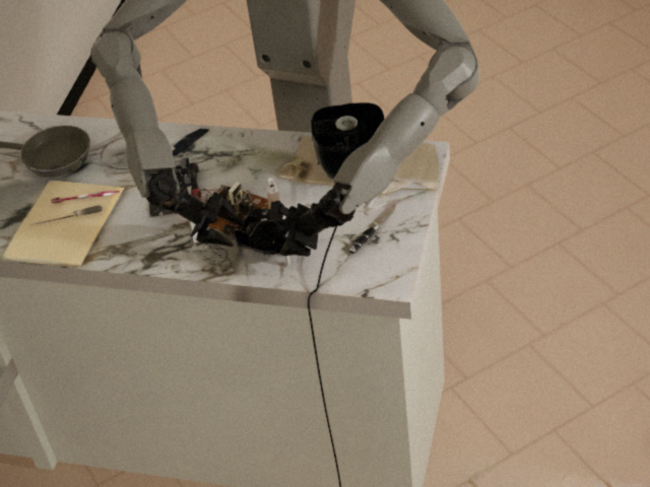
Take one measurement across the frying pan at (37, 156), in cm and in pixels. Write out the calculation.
Actual size ≈ 19.8 cm
Edges: (21, 161), (90, 142)
Size in pixels = √((90 − 21)² + (161 − 142)²) = 72 px
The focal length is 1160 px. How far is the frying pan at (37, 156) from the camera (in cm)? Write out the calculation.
Depth = focal length × actual size / size in pixels = 1160 × 19.8 / 72 = 319.0 cm
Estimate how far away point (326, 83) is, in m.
3.182
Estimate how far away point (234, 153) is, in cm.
321.2
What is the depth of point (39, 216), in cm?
310.8
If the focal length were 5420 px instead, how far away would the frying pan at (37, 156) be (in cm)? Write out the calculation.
Depth = focal length × actual size / size in pixels = 5420 × 19.8 / 72 = 1490.5 cm
